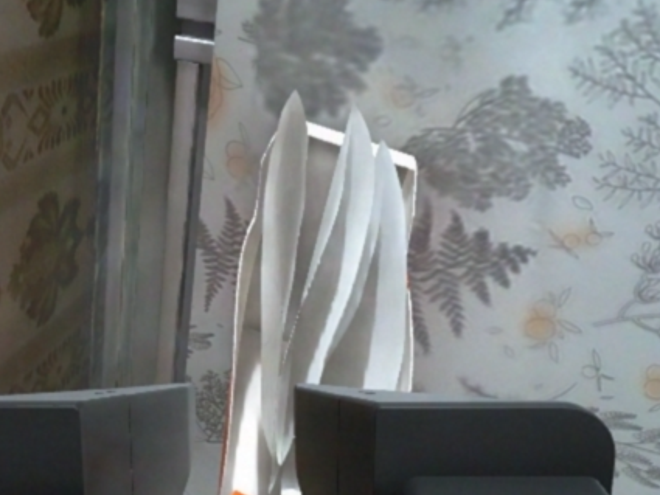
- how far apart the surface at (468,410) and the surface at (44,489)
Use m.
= 0.052
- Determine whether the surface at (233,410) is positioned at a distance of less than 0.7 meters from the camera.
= yes
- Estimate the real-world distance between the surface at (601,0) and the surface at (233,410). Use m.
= 0.221
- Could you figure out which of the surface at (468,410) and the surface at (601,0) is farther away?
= surface at (601,0)
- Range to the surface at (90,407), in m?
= 0.102
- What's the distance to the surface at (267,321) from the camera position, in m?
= 0.320
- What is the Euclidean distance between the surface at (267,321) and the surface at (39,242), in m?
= 0.137
